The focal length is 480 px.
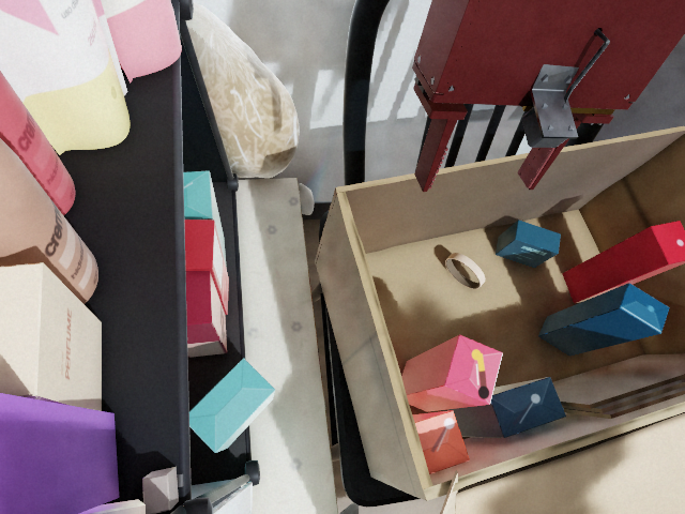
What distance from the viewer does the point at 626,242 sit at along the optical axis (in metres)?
0.64

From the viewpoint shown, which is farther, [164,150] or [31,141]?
[164,150]

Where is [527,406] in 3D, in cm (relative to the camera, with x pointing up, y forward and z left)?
(-17.1, 54.5, -21.2)

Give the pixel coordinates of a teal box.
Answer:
[247, 399]

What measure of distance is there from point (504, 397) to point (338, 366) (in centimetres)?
23.1

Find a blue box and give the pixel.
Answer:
(615,305)

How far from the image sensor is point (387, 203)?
1.883ft

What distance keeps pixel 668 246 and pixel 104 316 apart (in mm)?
627

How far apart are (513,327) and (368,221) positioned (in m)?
0.30

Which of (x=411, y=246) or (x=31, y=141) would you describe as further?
(x=411, y=246)

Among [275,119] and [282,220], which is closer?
[275,119]

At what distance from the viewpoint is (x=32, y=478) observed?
18.6cm

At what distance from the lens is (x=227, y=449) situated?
23.88 inches

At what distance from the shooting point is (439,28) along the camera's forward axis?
291 mm

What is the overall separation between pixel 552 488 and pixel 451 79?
39.8 cm

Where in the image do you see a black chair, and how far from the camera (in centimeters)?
[344,421], 65.1 centimeters

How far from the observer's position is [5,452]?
0.556 ft

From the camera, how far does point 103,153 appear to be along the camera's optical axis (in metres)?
0.36

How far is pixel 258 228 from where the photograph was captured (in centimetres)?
73.5

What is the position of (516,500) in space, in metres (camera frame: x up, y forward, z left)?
(-0.231, 0.452, -0.165)
